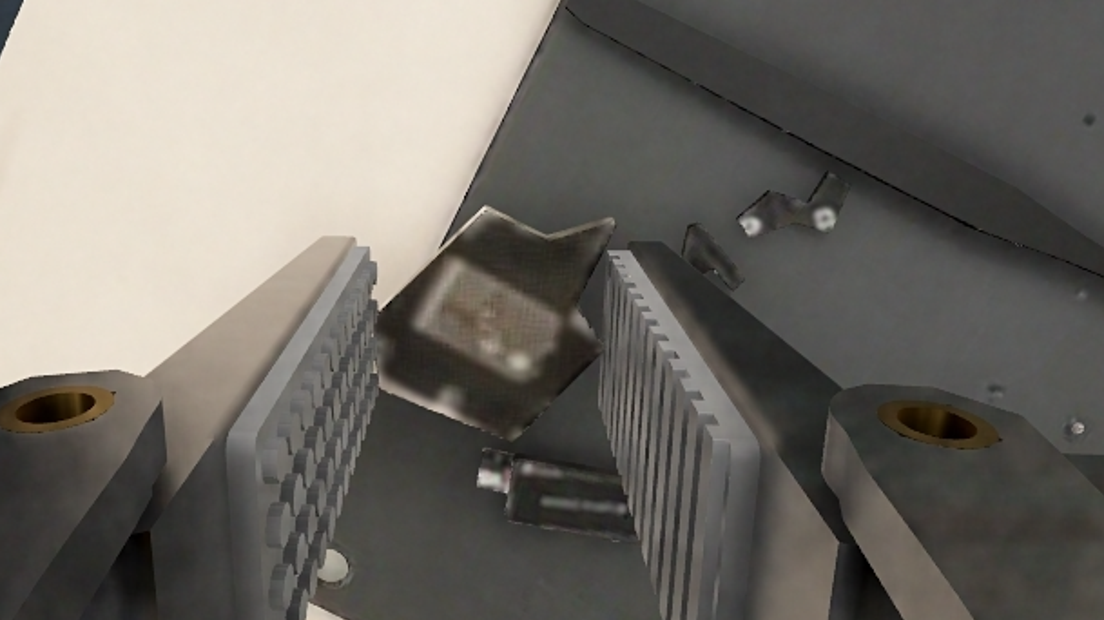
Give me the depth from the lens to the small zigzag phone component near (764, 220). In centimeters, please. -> 14.1 centimeters.
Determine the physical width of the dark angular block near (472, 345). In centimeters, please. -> 2.9 centimeters.
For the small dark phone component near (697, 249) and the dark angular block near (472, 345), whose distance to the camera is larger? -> The small dark phone component.
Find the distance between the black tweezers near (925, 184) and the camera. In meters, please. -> 0.135 meters.
